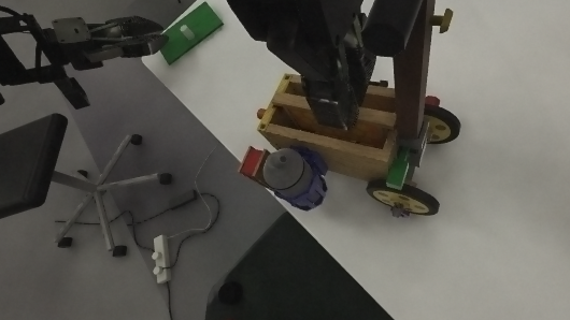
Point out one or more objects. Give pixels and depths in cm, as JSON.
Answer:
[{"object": "lid", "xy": [198, 26], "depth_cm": 64.1}, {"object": "bee smoker", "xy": [291, 169], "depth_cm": 26.2}, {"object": "office chair", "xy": [19, 166], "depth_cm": 125.5}, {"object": "handle", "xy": [407, 2], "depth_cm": 10.5}, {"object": "wheel", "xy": [411, 199], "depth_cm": 26.9}, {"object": "power strip", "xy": [164, 261], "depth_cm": 135.2}]

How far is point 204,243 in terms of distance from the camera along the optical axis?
4.428ft

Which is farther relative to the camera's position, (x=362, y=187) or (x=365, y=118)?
(x=362, y=187)

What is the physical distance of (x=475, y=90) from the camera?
13.81 inches

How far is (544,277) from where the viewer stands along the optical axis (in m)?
0.249

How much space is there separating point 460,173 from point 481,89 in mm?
127

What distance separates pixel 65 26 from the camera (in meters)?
0.534

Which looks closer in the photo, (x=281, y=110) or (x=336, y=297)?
(x=281, y=110)

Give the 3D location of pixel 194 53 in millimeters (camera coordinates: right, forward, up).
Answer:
(-190, 628, 232)

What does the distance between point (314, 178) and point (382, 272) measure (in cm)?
14.1

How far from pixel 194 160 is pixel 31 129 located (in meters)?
0.667

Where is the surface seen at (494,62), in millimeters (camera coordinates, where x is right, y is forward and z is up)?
(294, 356, 136)

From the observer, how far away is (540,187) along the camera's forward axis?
0.279 meters

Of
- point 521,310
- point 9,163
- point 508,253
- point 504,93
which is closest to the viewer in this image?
point 521,310

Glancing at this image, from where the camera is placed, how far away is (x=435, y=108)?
283mm

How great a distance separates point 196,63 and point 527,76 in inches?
22.88

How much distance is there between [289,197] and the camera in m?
0.295

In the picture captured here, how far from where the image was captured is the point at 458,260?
28.4cm
